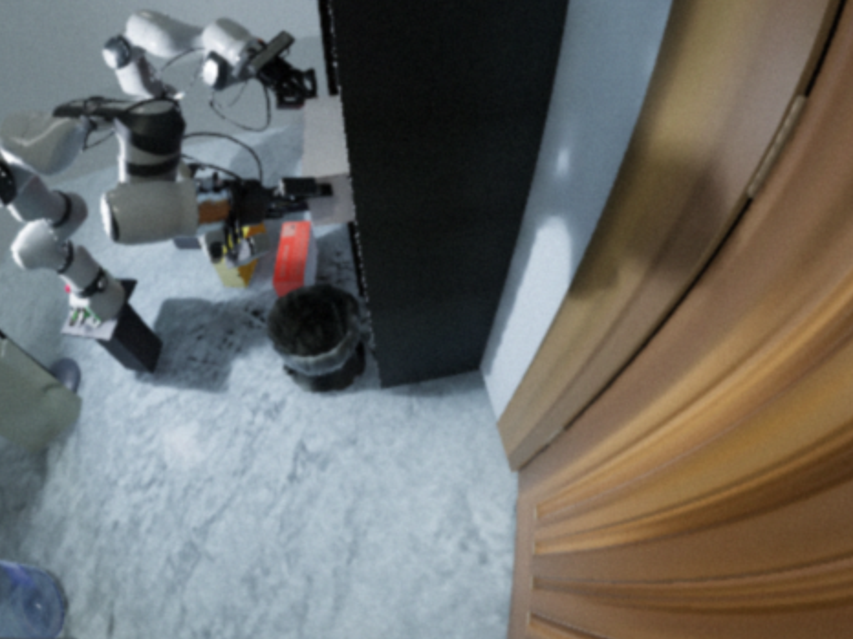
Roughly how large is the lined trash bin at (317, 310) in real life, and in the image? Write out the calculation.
Actual size ~ 33.8 cm
Edges: (310, 285), (320, 393)
Apparent size = sqrt((320 - 310)**2 + (393 - 285)**2) = 108 px
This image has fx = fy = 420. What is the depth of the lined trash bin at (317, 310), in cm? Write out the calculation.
Depth = focal length * actual size / apparent size = 420 * 33.8 / 108 = 131.4 cm
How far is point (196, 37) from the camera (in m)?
0.89
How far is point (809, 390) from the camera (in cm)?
19.1
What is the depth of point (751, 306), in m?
0.28
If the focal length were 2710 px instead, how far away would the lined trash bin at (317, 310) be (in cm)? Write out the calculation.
Depth = focal length * actual size / apparent size = 2710 * 33.8 / 108 = 848.1 cm
